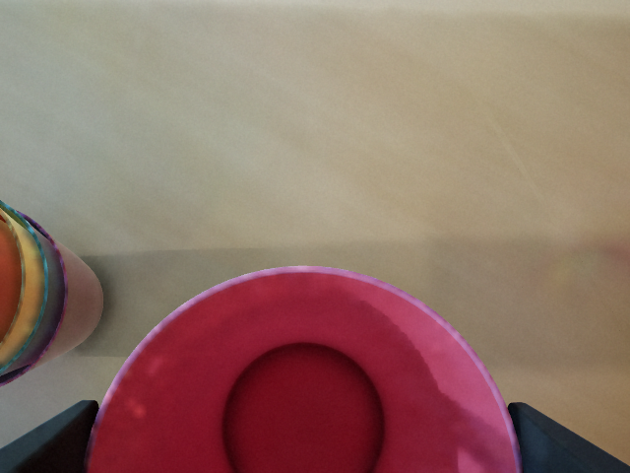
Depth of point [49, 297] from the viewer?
21.1 centimeters
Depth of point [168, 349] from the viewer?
11.0 centimeters
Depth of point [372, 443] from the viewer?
17.5 centimeters
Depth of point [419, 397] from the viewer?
14.0 centimeters
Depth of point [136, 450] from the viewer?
11.4 centimeters
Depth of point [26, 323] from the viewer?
19.9 centimeters
